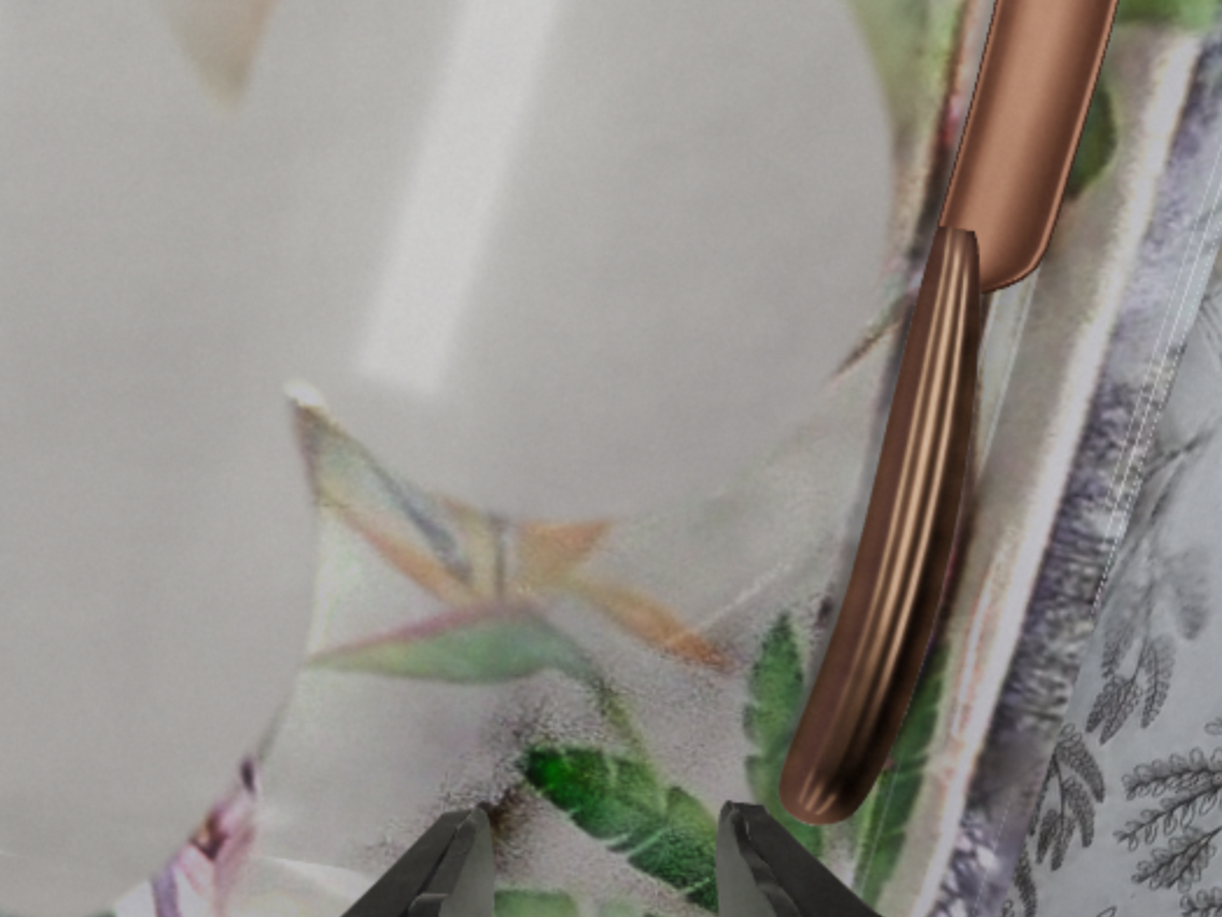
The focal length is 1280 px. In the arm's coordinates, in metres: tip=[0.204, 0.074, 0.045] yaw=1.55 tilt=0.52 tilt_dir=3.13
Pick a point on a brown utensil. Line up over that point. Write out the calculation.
Brown utensil: at (1022, 138)
Going straight down, the gripper lands at: (595, 573)
Error right in the picture ≈ 0.067 m
Error up in the picture ≈ 0.067 m
Picture right, in the arm's axes = (cos(yaw), sin(yaw)) = (cos(1.55), sin(1.55)) = (0.021, 1.000)
Picture up, in the arm's axes = (-sin(yaw), cos(yaw)) = (-1.000, 0.021)
Move = error right × picture right + error up × picture up = 0.067 × (0.021, 1.000) + 0.067 × (-1.000, 0.021) = (-0.066, 0.068) m
Target = tip + move = (0.204, 0.074) + (-0.066, 0.068) = (0.138, 0.142) m
Distance to move = √((-0.066)² + 0.068²) = 0.095 m
Lined up before the move (within 0.02 m)? 0.095 ≥ 0.02, so no
